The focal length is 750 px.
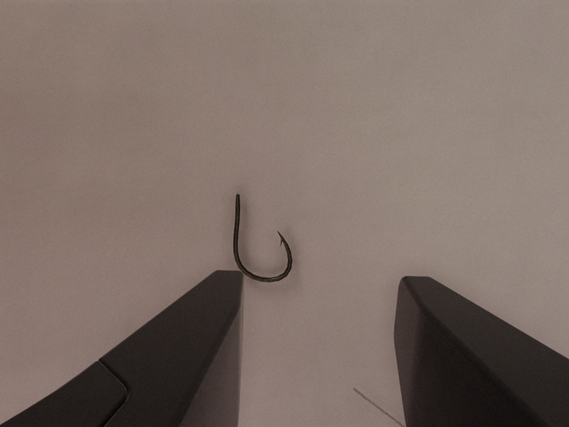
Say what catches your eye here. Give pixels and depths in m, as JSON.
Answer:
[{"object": "dark fishing hook", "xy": [249, 274], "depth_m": 0.139}]

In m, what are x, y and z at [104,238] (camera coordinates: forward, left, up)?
(0.138, 0.034, -0.005)

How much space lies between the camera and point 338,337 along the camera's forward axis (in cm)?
14.6

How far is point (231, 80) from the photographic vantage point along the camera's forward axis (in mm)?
127

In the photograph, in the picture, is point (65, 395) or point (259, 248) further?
point (259, 248)

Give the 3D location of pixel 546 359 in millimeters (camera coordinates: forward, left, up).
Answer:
(75, -26, -15)

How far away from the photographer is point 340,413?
15.3cm

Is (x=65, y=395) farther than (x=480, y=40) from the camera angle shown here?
No

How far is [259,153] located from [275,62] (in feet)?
0.053

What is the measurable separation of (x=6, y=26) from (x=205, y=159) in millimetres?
40

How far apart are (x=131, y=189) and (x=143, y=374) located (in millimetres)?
71

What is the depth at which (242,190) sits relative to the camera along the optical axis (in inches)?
5.29

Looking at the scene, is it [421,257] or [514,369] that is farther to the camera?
[421,257]

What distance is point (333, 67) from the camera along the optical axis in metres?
0.126

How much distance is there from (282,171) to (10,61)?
0.050 meters

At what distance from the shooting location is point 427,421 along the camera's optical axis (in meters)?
0.089

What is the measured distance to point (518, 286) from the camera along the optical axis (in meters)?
0.141

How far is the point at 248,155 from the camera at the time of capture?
0.132 metres
